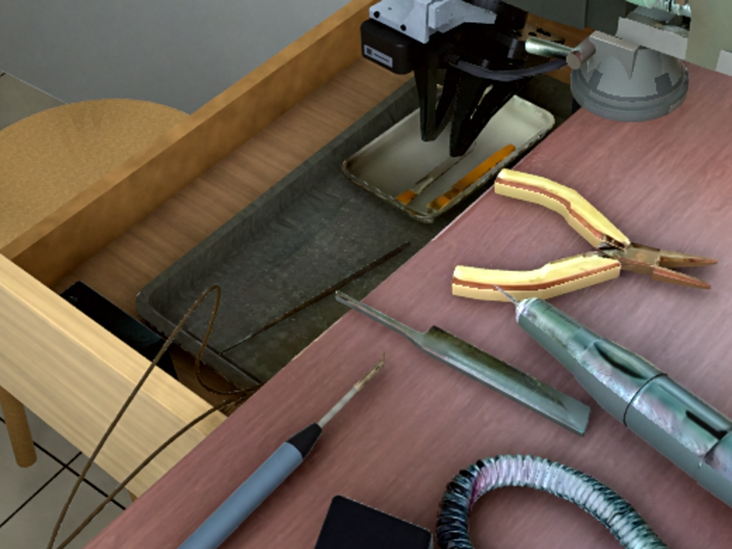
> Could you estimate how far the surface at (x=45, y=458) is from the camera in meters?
1.663 metres
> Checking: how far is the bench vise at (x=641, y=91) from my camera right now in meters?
0.677 metres
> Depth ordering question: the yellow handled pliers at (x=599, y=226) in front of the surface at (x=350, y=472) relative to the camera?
no
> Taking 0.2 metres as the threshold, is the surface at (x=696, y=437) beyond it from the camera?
yes
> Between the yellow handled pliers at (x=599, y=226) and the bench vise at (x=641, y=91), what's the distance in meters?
0.105 metres
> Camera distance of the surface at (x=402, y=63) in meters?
0.786 metres
